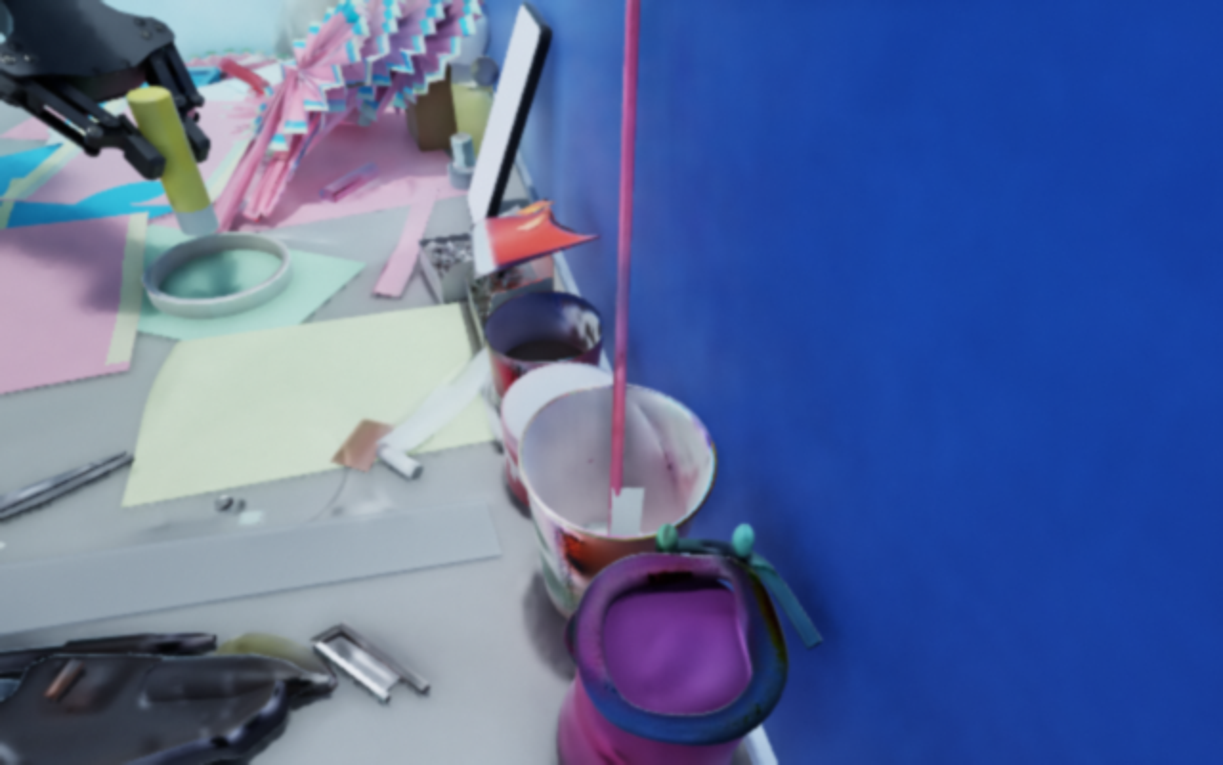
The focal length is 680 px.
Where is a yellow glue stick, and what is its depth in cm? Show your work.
Location: (195, 213)
Edges: (168, 145), (202, 235)
Size in the image = √((202 − 168)² + (235 − 145)²) = 96 px
Actual size ≈ 5.4 cm
Depth = focal length × actual size / size in the image = 680 × 5.4 / 96 = 38.3 cm
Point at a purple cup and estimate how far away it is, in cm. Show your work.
Location: (646, 685)
Edges: (564, 644), (819, 644)
Size in the image = 819 − 564 = 255 px
Actual size ≈ 7.1 cm
Depth = focal length × actual size / size in the image = 680 × 7.1 / 255 = 18.9 cm
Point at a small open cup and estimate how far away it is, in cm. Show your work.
Location: (578, 337)
Edges: (489, 360), (599, 313)
Size in the image = √((599 − 489)² + (360 − 313)²) = 120 px
Actual size ≈ 6.6 cm
Depth = focal length × actual size / size in the image = 680 × 6.6 / 120 = 37.4 cm
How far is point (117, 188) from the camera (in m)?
0.533
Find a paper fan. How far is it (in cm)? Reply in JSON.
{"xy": [283, 104], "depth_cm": 52.5}
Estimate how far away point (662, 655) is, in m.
0.192
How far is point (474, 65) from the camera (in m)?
0.535
